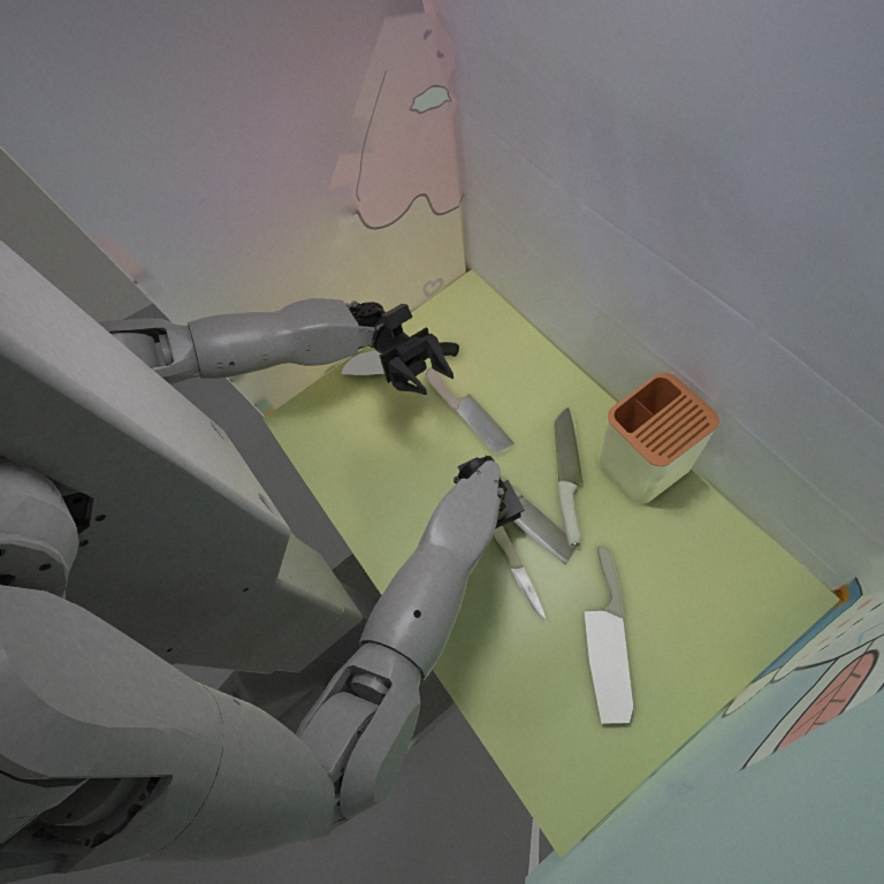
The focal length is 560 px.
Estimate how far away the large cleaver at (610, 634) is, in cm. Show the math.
Physical span ≈ 6.6 cm
Edges: (587, 637), (624, 633)
Span in the image = √((624 − 587)² + (637 − 633)²) = 37 px
Depth = focal length × physical span ÷ span in the image = 560 × 6.6 ÷ 37 = 99.9 cm
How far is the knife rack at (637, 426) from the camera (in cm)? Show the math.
Physical span ≈ 22.6 cm
Edges: (612, 477), (696, 393)
Span in the image = √((696 − 612)² + (477 − 393)²) = 119 px
Depth = focal length × physical span ÷ span in the image = 560 × 22.6 ÷ 119 = 106.4 cm
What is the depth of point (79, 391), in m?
0.346
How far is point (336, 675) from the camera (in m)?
0.671
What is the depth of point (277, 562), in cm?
65.4
